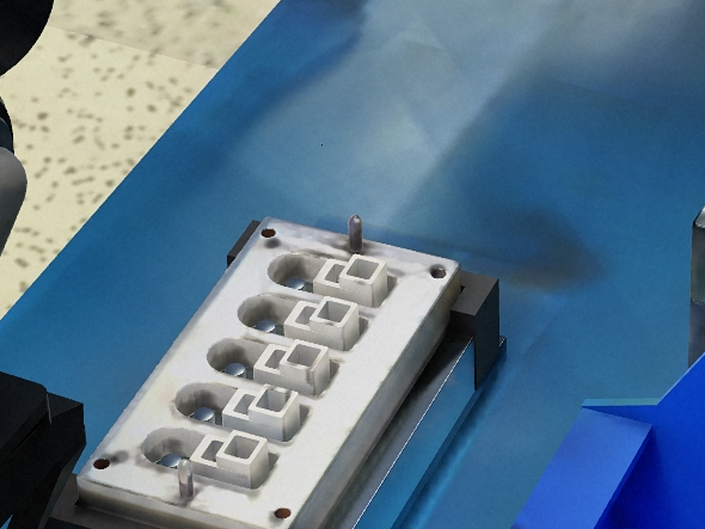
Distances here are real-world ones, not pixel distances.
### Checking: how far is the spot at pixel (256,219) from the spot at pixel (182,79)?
1.60 m.

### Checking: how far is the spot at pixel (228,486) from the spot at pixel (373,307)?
0.11 m.

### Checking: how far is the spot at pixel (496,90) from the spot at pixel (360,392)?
0.27 m.

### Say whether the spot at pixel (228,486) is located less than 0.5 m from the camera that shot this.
Nope.

